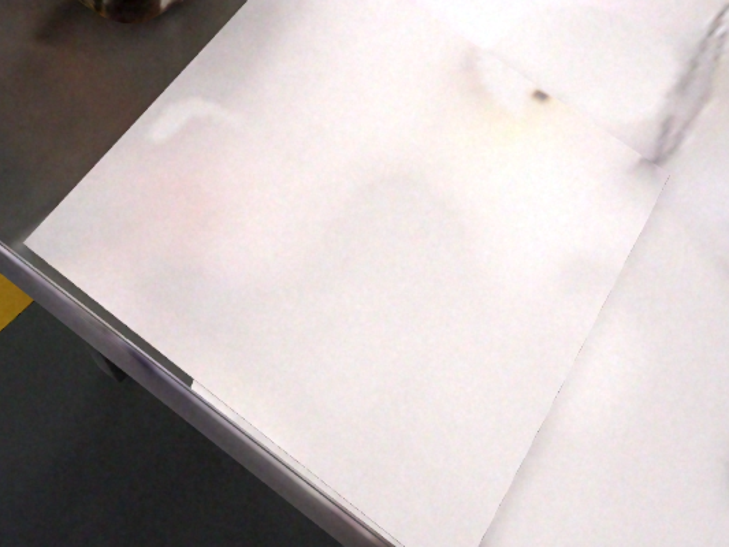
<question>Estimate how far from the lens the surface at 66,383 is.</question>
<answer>roughly 1.204 m</answer>
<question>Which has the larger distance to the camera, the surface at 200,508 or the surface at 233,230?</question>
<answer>the surface at 200,508</answer>
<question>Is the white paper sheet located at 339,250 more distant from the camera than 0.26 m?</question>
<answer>yes</answer>
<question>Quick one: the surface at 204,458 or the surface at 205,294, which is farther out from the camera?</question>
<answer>the surface at 204,458</answer>
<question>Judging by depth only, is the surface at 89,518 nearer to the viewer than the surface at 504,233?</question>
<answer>no</answer>
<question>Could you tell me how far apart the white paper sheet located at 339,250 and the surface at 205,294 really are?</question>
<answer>roughly 0.059 m</answer>
